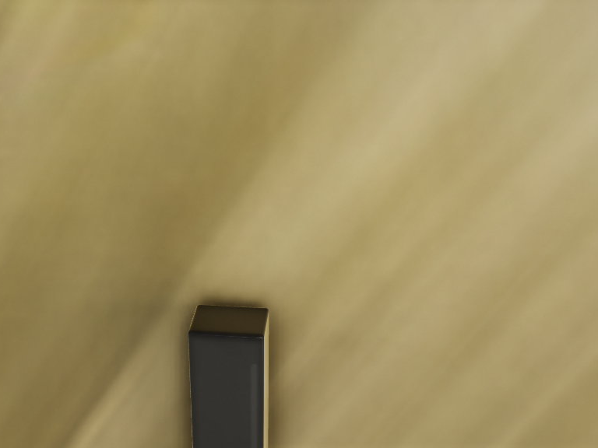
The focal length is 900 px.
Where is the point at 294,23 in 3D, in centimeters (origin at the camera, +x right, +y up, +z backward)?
(-0.1, 2.7, -12.0)

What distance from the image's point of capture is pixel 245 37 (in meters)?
0.121

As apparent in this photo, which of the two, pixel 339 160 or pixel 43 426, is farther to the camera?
pixel 43 426

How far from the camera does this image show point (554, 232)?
130mm

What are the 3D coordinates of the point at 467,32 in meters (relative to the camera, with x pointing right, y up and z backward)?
(0.022, 0.025, -0.119)

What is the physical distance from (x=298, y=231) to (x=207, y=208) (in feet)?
0.045

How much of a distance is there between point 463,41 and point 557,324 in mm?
46

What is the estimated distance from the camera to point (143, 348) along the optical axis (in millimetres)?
143

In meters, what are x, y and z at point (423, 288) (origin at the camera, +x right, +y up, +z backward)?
(0.019, -0.010, -0.135)

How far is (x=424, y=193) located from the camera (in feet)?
0.422

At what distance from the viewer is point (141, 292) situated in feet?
0.454

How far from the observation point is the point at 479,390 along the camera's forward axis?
142 mm

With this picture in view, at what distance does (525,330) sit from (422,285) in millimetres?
18

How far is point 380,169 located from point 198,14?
0.033 m

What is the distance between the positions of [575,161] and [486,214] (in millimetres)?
14

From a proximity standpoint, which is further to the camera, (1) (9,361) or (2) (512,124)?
(1) (9,361)

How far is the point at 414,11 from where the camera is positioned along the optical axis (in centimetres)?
11.8

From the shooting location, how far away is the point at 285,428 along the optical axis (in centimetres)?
14.8

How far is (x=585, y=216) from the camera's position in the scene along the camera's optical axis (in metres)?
0.129

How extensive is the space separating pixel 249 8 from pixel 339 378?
6.0 centimetres

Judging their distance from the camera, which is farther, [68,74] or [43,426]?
[43,426]
